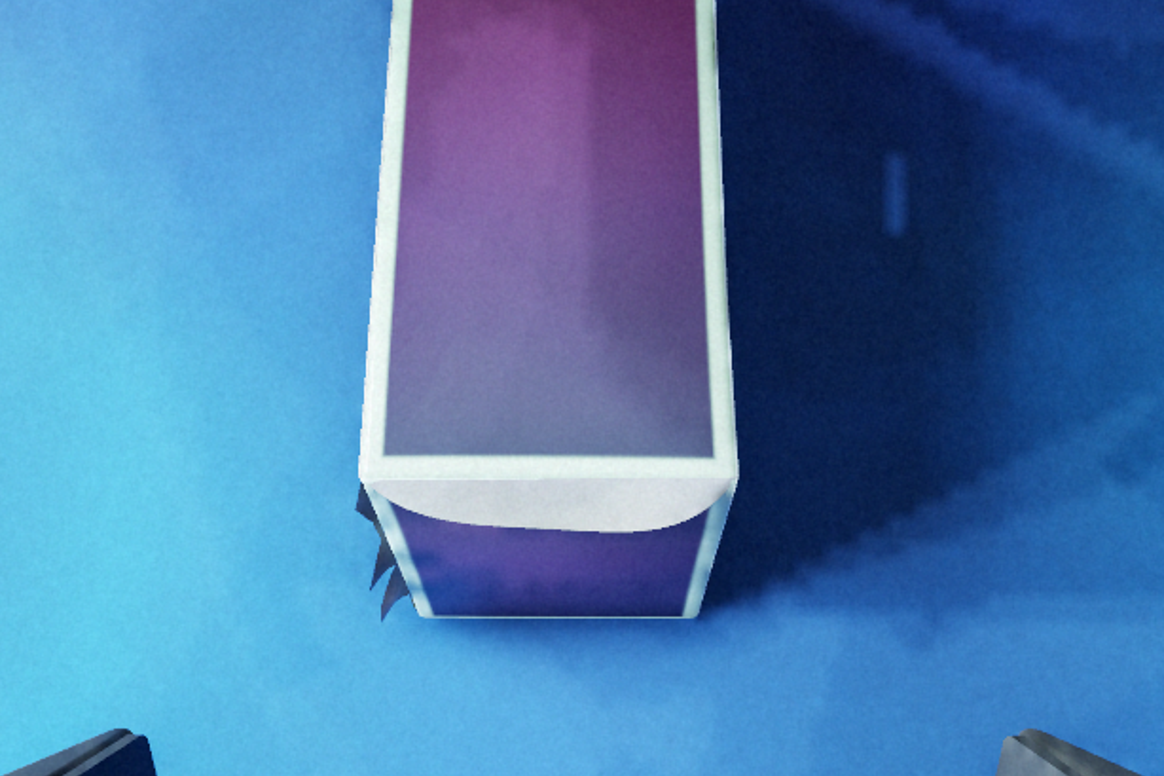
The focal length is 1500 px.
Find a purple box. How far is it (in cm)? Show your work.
Position in the image: (584, 389)
Edge pixels: (383, 129), (720, 129)
Apparent size = 720 - 383 = 337 px
Actual size ≈ 3.7 cm
Distance = focal length · actual size / apparent size = 1500 · 3.7 / 337 = 16.5 cm
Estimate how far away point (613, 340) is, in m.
0.152
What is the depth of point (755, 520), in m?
0.206
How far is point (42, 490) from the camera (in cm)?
20.7
